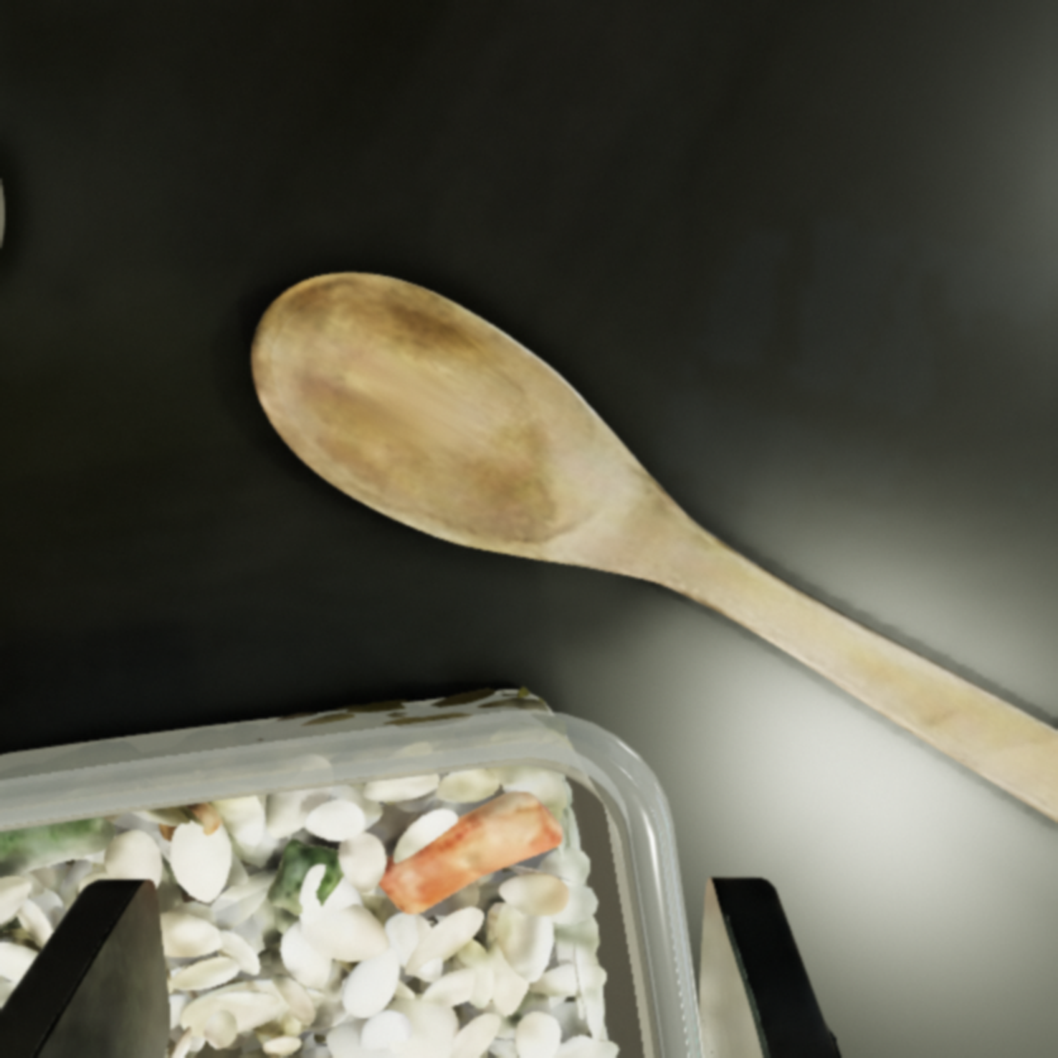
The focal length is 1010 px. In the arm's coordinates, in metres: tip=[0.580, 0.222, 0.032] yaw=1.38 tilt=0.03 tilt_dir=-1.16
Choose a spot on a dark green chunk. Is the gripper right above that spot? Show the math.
Dark green chunk: pixel (295, 852)
Spot straight below the gripper: (472, 735)
Offset right in the image ≈ -0.039 m
Offset up in the image ≈ -0.044 m
Image right, in the arm's axes = (cos(yaw), sin(yaw)) = (cos(1.38), sin(1.38)) = (0.190, 0.982)
Image up, in the arm's axes = (-sin(yaw), cos(yaw)) = (-0.982, 0.190)
Move = offset right · image right + offset up · image up = -0.039 · (0.190, 0.982) + (-0.044) · (-0.982, 0.190) = (0.036, -0.047) m
Goal = tip + move = (0.580, 0.222) + (0.036, -0.047) = (0.616, 0.175) m
Length of the move = √(0.036² + (-0.047)²) = 0.059 m
Lined up (within 0.02 m)? 0.059 ≥ 0.02, so no
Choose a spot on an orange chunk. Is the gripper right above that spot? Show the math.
Orange chunk: pixel (498, 837)
Spot straight below the gripper: (472, 735)
Offset right in the image ≈ 0.002 m
Offset up in the image ≈ -0.039 m
Image right, in the arm's axes = (cos(yaw), sin(yaw)) = (cos(1.38), sin(1.38)) = (0.190, 0.982)
Image up, in the arm's axes = (-sin(yaw), cos(yaw)) = (-0.982, 0.190)
Move = offset right · image right + offset up · image up = 0.002 · (0.190, 0.982) + (-0.039) · (-0.982, 0.190) = (0.039, -0.005) m
Goal = tip + move = (0.580, 0.222) + (0.039, -0.005) = (0.619, 0.217) m
Length of the move = √(0.039² + (-0.005)²) = 0.039 m
Lined up (within 0.02 m)? 0.039 ≥ 0.02, so no
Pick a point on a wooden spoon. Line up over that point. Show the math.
Wooden spoon: pixel (366, 351)
Spot straight below the gripper: (472, 735)
Offset right in the image ≈ -0.025 m
Offset up in the image ≈ 0.055 m
Image right, in the arm's axes = (cos(yaw), sin(yaw)) = (cos(1.38), sin(1.38)) = (0.190, 0.982)
Image up, in the arm's axes = (-sin(yaw), cos(yaw)) = (-0.982, 0.190)
Move = offset right · image right + offset up · image up = -0.025 · (0.190, 0.982) + 0.055 · (-0.982, 0.190) = (-0.059, -0.014) m
Goal = tip + move = (0.580, 0.222) + (-0.059, -0.014) = (0.521, 0.208) m
Length of the move = √((-0.059)² + (-0.014)²) = 0.061 m
Lined up to begin with (within 0.02 m)? 0.061 ≥ 0.02, so no
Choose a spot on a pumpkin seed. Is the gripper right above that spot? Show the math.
Pumpkin seed: pixel (362, 991)
Spot straight below the gripper: (472, 735)
Offset right in the image ≈ -0.027 m
Offset up in the image ≈ -0.077 m
Image right, in the arm's axes = (cos(yaw), sin(yaw)) = (cos(1.38), sin(1.38)) = (0.190, 0.982)
Image up, in the arm's axes = (-sin(yaw), cos(yaw)) = (-0.982, 0.190)
Move = offset right · image right + offset up · image up = -0.027 · (0.190, 0.982) + (-0.077) · (-0.982, 0.190) = (0.070, -0.041) m
Goal = tip + move = (0.580, 0.222) + (0.070, -0.041) = (0.650, 0.181) m
Length of the move = √(0.070² + (-0.041)²) = 0.081 m
Lined up (within 0.02 m)? 0.081 ≥ 0.02, so no
